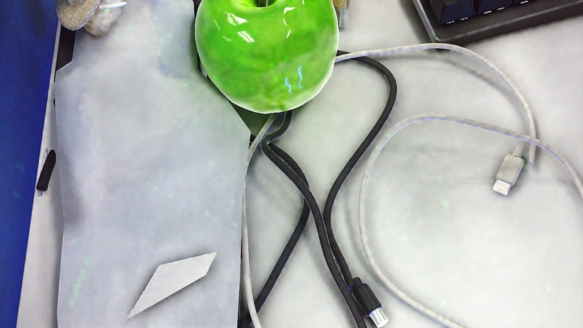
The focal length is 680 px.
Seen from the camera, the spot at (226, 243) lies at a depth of 34 cm.
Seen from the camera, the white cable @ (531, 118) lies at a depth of 39 cm.
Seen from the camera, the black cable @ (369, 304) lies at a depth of 34 cm.
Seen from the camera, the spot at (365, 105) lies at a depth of 41 cm.
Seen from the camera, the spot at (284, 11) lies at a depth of 35 cm.
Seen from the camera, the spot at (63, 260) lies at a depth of 33 cm.
